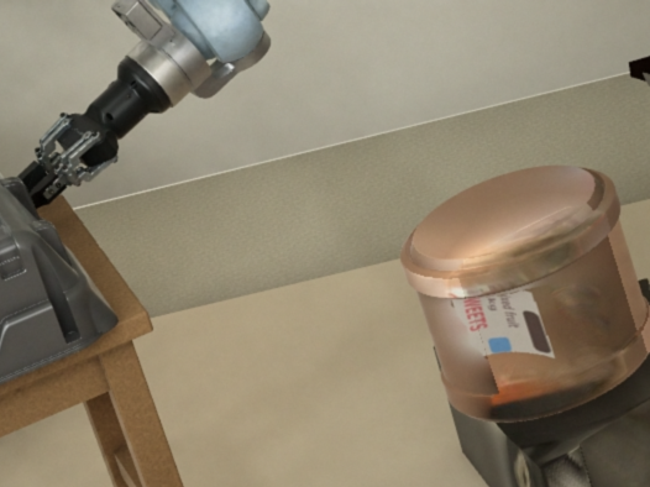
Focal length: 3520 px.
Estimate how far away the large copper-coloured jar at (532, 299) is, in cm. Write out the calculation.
Physical span: about 26.2 cm
Edge pixels: (492, 178), (569, 408)
Span in pixels = sqrt((569 - 492)^2 + (408 - 178)^2) = 243 px
Depth = focal length * physical span / span in pixels = 3520 * 26.2 / 243 = 379.5 cm
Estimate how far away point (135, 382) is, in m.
3.508
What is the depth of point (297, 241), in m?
4.483
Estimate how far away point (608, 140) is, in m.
4.468
